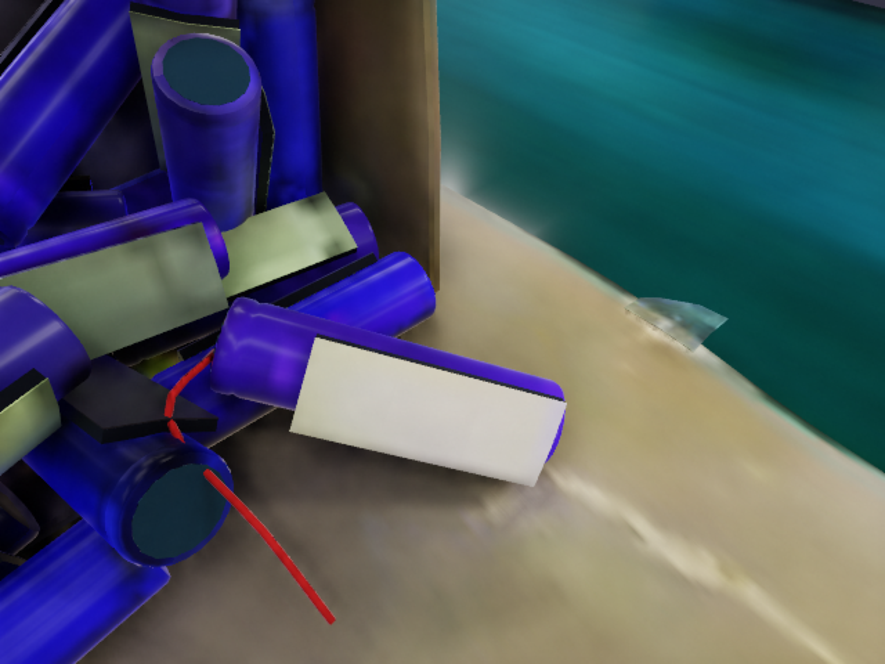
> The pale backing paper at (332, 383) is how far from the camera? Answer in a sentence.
I'd say 0.104 m.
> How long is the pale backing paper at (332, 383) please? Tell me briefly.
Looks like 0.048 m.
